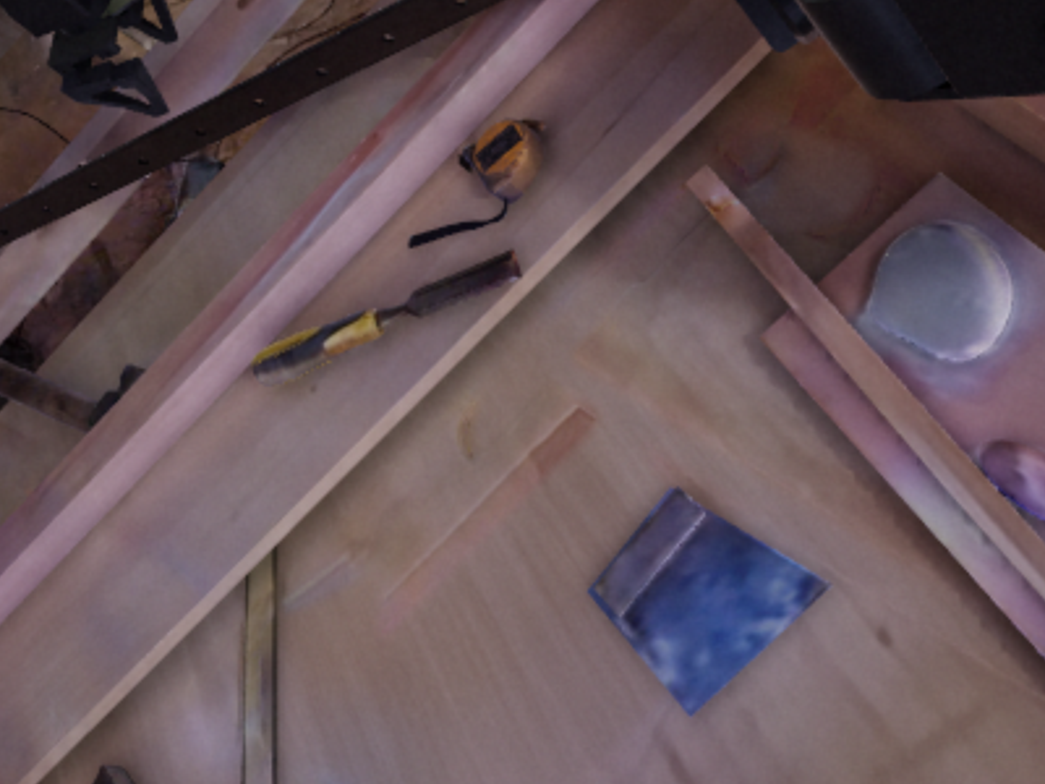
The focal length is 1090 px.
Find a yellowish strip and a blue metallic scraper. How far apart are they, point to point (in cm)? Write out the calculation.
Yellowish strip: pixel (259, 696), depth ≈ 84.7 cm
Blue metallic scraper: pixel (672, 591), depth ≈ 68.1 cm
Offset across the image ≈ 31.9 cm
Depth offset = 84.7 − 68.1 = 16.6 cm
Straight-line distance = √(offset across the image² + depth offset²) = √(31.9² + 16.6²) = 36.0 cm
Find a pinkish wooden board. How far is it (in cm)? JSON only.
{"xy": [957, 296], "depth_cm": 62.4}
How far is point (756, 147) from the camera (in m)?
0.78
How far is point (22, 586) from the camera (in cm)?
101.4
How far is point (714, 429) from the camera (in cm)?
71.2
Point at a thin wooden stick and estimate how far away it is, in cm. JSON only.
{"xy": [837, 330], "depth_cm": 65.7}
